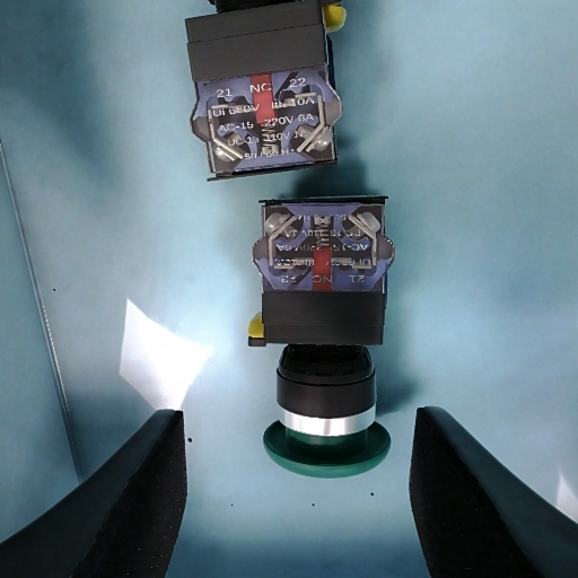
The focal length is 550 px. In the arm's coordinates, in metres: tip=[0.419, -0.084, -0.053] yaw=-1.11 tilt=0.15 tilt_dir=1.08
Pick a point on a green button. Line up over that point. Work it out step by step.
Green button: pixel (330, 399)
Where the gripper would land: (307, 387)
Offset right in the picture ≈ 0.006 m
Offset up in the picture ≈ -0.003 m
Picture right, in the arm's axes = (cos(yaw), sin(yaw)) = (cos(-1.11), sin(-1.11)) = (0.445, -0.896)
Picture up, in the arm's axes = (-sin(yaw), cos(yaw)) = (0.896, 0.445)
Move = offset right × picture right + offset up × picture up = 0.006 × (0.445, -0.896) + (-0.003) × (0.896, 0.445) = (0.000, -0.007) m
Goal = tip + move = (0.419, -0.084) + (0.000, -0.007) = (0.419, -0.091) m
Length of the move = √(0.000² + (-0.007)²) = 0.007 m
Lined up already (within 0.02 m)? 0.007 < 0.02, so yes
